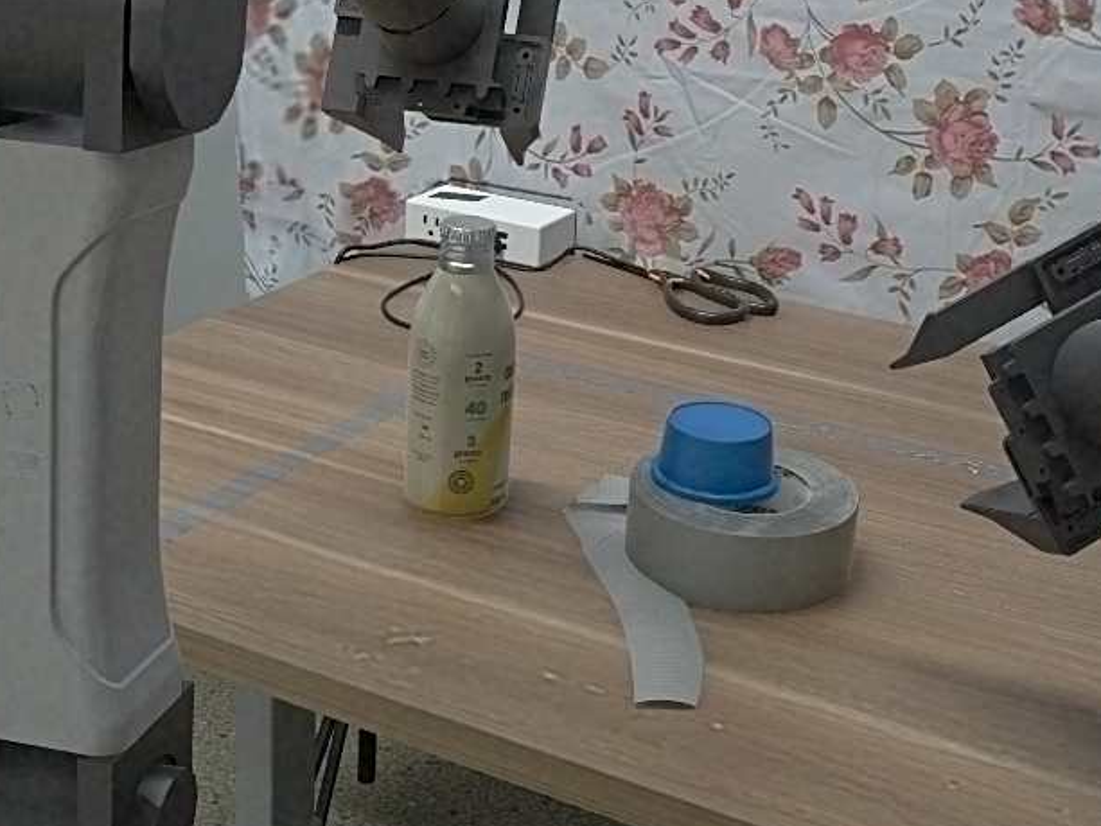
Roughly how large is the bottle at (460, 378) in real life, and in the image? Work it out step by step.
Real span ≈ 15.2 cm
Edge pixels: (456, 518), (464, 274)
Span in the image = sqrt((464 - 456)^2 + (518 - 274)^2) = 244 px
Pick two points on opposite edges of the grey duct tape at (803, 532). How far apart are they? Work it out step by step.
Real span ≈ 14.9 cm
Edge pixels: (614, 601), (858, 510)
Span in the image = sqrt((858 - 614)^2 + (601 - 510)^2) = 260 px
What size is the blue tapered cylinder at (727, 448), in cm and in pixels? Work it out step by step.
Real span ≈ 6.5 cm
Edge pixels: (661, 448), (773, 448)
Span in the image = 773 - 661 = 112 px
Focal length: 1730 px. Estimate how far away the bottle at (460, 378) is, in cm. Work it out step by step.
Depth = focal length * real span / span in the image = 1730 * 15.2 / 244 = 107.8 cm
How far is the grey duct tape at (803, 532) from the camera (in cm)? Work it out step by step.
Depth = focal length * real span / span in the image = 1730 * 14.9 / 260 = 99.1 cm
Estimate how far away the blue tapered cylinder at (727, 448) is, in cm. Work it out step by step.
Depth = focal length * real span / span in the image = 1730 * 6.5 / 112 = 100.4 cm
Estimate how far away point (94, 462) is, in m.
0.529
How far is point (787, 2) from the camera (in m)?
1.441
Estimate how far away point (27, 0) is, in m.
0.493
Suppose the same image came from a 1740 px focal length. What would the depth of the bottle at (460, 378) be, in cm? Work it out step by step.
Depth = focal length * real span / span in the image = 1740 * 15.2 / 244 = 108.4 cm
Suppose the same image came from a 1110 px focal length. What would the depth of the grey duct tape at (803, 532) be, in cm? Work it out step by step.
Depth = focal length * real span / span in the image = 1110 * 14.9 / 260 = 63.6 cm
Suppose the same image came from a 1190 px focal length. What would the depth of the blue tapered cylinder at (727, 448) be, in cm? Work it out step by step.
Depth = focal length * real span / span in the image = 1190 * 6.5 / 112 = 69.1 cm
